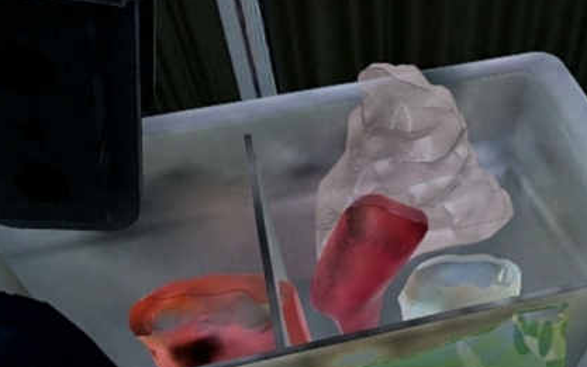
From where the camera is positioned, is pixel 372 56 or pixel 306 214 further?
pixel 372 56

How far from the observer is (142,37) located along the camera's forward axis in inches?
4.31

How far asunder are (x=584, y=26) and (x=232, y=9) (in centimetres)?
36.3

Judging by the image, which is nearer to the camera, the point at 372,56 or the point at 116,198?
the point at 116,198

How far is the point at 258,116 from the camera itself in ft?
0.358

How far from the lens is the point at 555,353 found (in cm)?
7.8

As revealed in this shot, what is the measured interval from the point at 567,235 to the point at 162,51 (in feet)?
2.032

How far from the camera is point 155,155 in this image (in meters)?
0.112

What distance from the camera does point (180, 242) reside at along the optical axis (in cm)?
12.5

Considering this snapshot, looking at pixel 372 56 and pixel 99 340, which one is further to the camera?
pixel 372 56

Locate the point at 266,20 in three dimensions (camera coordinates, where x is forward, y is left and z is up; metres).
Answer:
(0.558, 0.024, 0.162)

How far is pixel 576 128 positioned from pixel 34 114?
0.292 ft

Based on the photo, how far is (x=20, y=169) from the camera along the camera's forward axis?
7.5 centimetres

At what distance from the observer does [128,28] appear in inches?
2.76

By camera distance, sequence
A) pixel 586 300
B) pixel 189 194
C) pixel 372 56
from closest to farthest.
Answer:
pixel 586 300
pixel 189 194
pixel 372 56

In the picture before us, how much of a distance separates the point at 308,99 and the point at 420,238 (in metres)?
0.040

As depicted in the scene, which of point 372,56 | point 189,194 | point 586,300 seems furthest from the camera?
point 372,56

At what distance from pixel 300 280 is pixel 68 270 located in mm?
53

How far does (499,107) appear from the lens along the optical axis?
113mm

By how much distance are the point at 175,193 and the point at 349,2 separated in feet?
1.533

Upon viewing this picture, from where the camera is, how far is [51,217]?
0.262 feet

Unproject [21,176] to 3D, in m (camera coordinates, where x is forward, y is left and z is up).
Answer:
(0.076, 0.035, 0.001)

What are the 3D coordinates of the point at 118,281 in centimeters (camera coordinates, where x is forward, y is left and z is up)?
(13.0, 4.0, -2.4)
